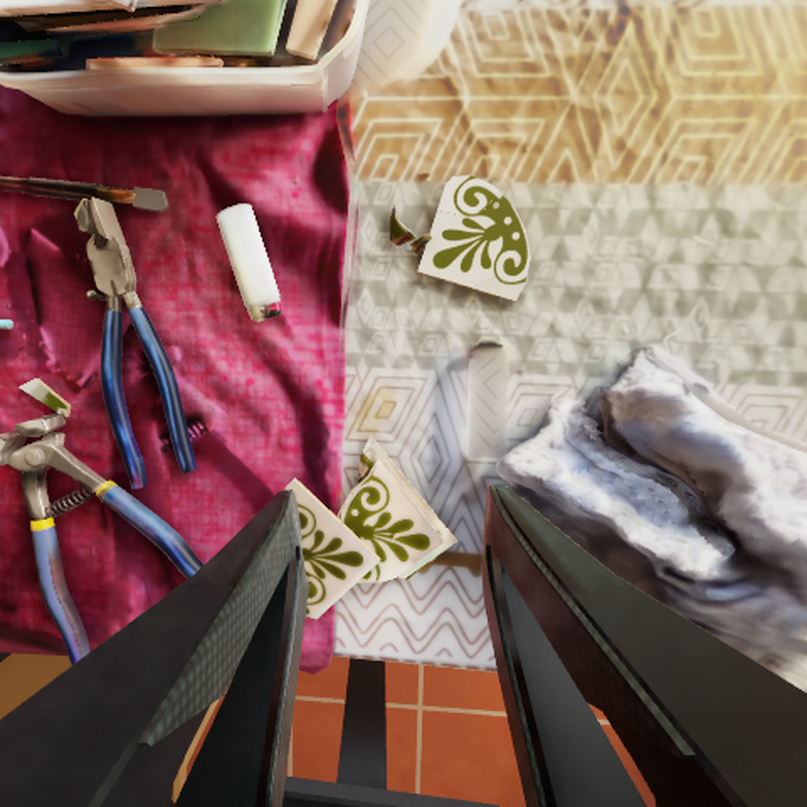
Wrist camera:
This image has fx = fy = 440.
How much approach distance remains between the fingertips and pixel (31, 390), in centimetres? 20.4 cm
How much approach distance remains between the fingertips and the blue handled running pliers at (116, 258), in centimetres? 23.0 cm
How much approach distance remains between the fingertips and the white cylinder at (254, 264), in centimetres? 23.0 cm
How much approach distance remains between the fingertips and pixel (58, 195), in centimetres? 26.1 cm
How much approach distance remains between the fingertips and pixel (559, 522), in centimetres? 14.4 cm
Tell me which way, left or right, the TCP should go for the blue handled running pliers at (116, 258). Left
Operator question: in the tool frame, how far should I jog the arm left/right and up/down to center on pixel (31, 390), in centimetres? 25.1 cm left, then 9.2 cm down
